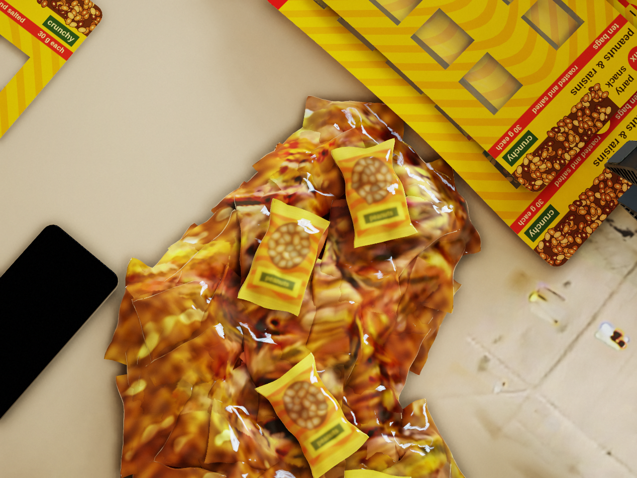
Along the viewing direction, how far away is pixel (425, 347), in meters?
Answer:
1.42
Depth reading at pixel (621, 455), in meters?
Answer:
1.41
How far away from the viewer does pixel (311, 273) sit, in meters?
Answer:
1.39
What's the as-the-crow-flies distance from pixel (565, 266) to pixel (425, 347), in meters?
Answer:
0.14
i need the depth for pixel (414, 201)
In meters, please.
Answer:
1.41
